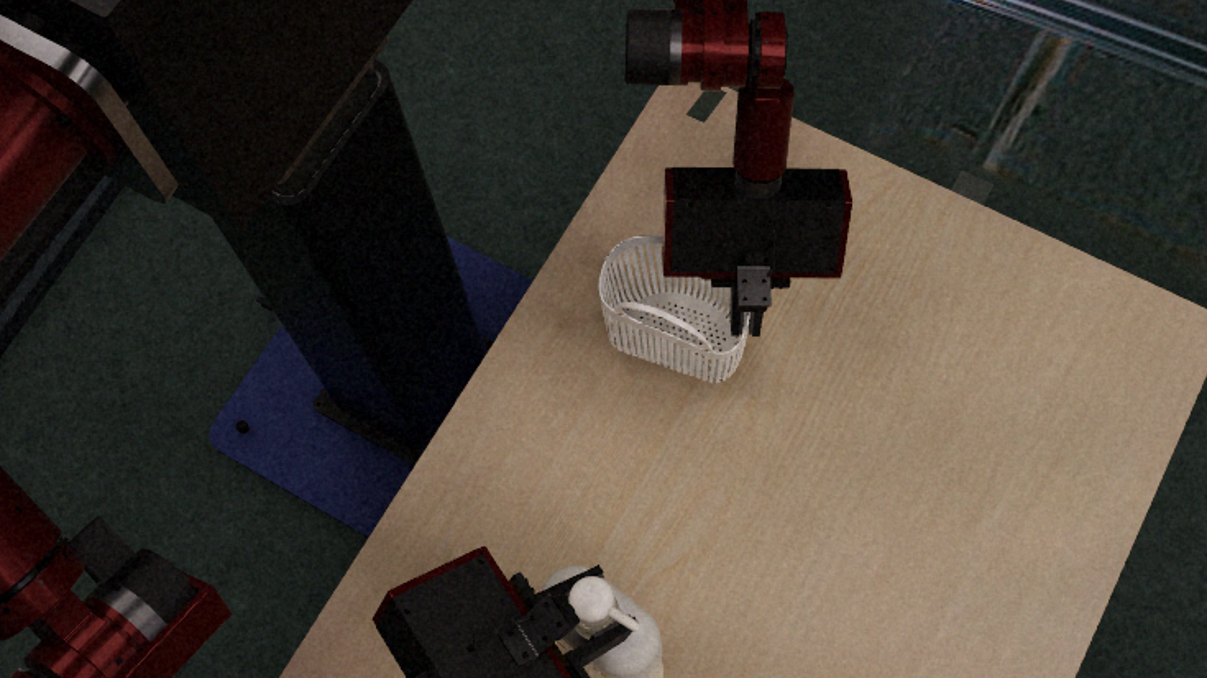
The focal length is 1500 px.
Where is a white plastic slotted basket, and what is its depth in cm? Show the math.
Pixel: (664, 353)
Endpoints: (599, 278), (746, 330)
Apparent size = sqrt((746 - 599)^2 + (330 - 278)^2) = 156 px
Actual size: about 14.9 cm
Depth = focal length * actual size / apparent size = 1500 * 14.9 / 156 = 143.3 cm
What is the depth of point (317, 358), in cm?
182.3
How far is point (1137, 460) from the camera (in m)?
1.358
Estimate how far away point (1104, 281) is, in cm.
143.3
